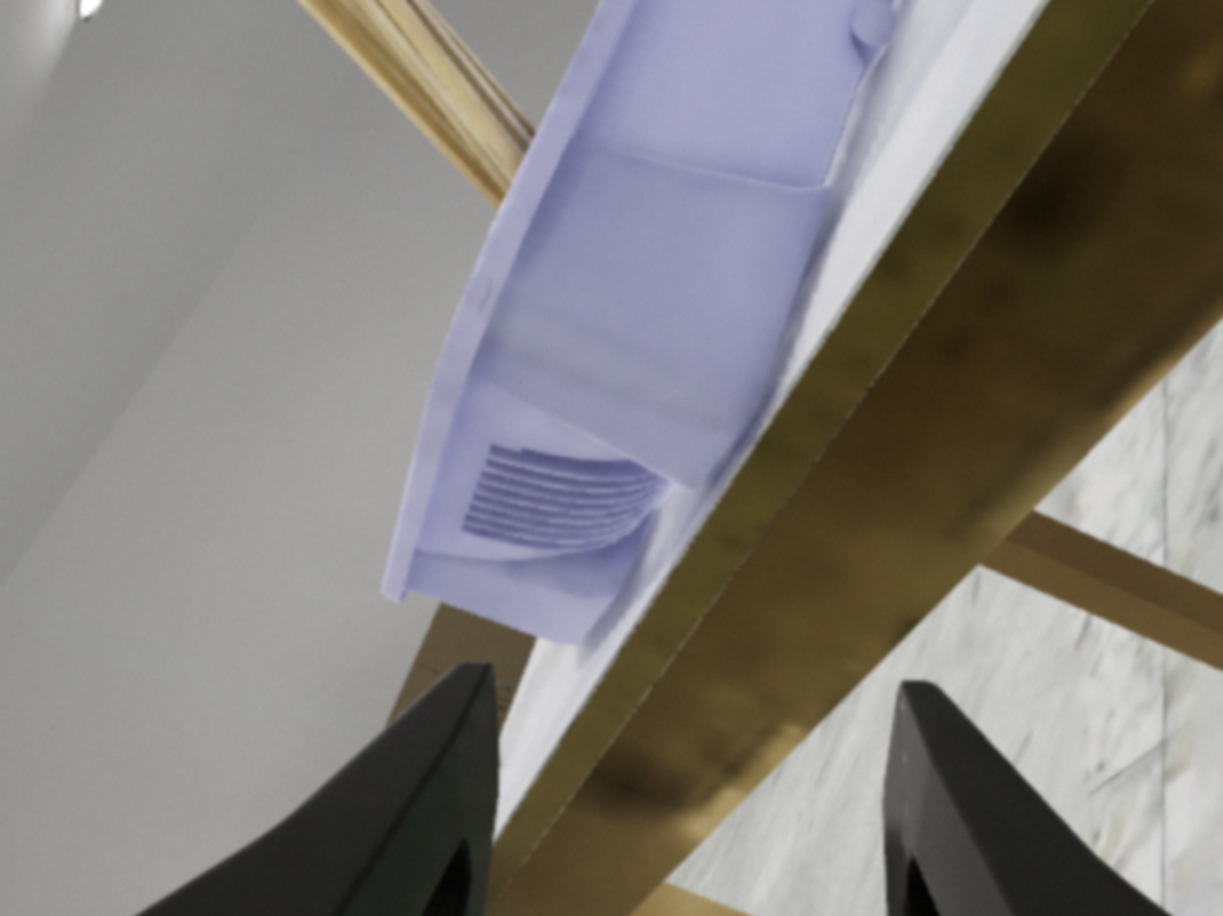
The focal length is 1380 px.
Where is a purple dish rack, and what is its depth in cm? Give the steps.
Location: (544, 436)
Opposite edges: (488, 235), (778, 342)
Size in the image = sqrt((778 - 488)**2 + (342 - 235)**2) = 309 px
True size ~ 8.5 cm
Depth = focal length * true size / size in the image = 1380 * 8.5 / 309 = 38.0 cm
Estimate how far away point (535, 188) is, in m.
0.37
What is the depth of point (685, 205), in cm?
39.2
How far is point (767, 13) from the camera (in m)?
0.43
